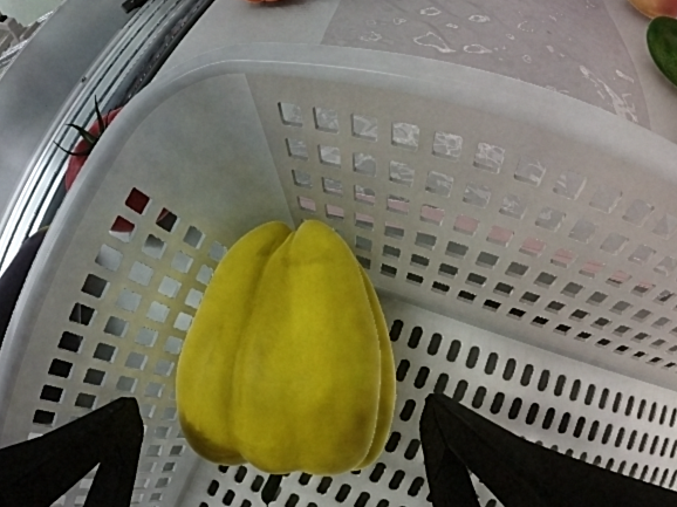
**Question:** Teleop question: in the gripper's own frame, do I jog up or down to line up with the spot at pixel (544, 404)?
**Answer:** Down.

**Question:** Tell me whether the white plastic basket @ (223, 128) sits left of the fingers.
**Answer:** Yes.

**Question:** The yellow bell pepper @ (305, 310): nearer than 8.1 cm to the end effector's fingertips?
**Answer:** Yes.

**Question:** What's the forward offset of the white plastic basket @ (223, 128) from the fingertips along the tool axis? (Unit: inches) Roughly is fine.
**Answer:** 2 in.

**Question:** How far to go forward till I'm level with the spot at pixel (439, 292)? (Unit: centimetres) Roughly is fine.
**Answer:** 5 cm.

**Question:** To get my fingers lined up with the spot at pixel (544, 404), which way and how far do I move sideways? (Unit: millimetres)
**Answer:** Right 116 mm.

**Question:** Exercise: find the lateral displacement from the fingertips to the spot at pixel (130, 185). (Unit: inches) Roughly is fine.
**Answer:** Left 2 in.

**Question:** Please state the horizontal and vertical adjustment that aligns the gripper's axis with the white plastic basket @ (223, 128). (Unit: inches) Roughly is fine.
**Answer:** Left 1 in, up 3 in.

